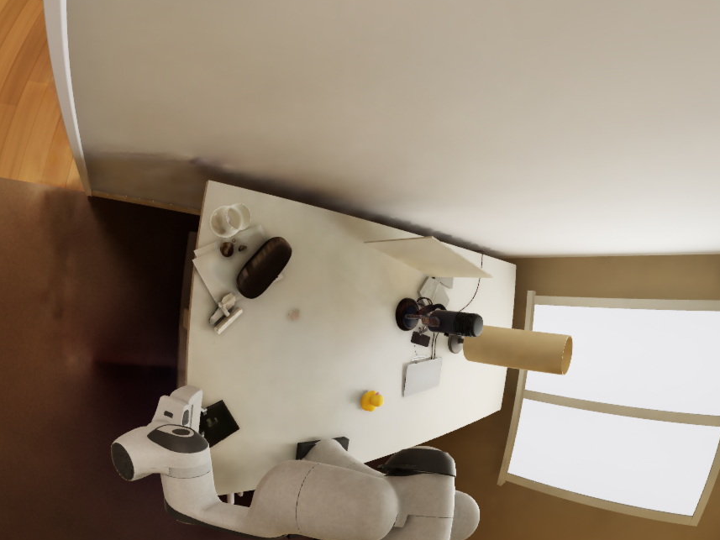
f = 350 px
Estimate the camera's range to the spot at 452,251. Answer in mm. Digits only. 908
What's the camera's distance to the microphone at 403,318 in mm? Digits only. 1129
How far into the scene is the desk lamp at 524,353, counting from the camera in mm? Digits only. 1065
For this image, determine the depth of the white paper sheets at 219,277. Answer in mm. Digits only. 752
